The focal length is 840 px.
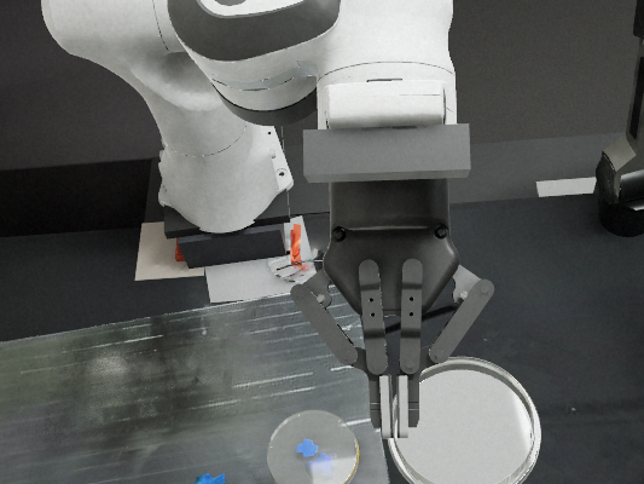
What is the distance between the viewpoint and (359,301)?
0.514 m

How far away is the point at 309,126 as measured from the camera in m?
2.319

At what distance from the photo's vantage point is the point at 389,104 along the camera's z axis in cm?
44.6

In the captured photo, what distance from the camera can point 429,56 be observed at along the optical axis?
0.501 metres

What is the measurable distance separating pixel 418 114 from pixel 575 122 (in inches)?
75.08

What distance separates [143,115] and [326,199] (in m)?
0.387

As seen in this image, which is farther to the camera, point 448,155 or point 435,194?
point 435,194

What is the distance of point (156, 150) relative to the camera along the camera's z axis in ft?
4.533

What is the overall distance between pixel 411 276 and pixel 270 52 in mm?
160

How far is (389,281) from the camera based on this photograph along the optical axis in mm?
513

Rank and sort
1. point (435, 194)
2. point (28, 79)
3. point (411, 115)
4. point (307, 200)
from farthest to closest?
point (28, 79) → point (307, 200) → point (435, 194) → point (411, 115)

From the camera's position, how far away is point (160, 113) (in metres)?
0.976

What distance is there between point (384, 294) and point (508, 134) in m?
1.806

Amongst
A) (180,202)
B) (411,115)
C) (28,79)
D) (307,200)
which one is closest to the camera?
(411,115)

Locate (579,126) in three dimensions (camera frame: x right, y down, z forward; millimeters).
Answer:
(684, -307, 2223)

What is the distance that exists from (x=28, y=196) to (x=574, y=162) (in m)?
0.909

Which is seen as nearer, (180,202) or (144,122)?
(180,202)

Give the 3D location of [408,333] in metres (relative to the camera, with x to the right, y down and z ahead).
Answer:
(0.052, 0.055, 0.505)

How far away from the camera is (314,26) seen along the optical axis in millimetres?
499

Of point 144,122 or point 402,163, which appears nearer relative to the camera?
point 402,163

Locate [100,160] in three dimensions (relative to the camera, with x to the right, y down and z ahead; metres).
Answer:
(-0.362, -0.134, 1.382)

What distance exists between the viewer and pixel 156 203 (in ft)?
4.202

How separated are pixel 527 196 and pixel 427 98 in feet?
2.783
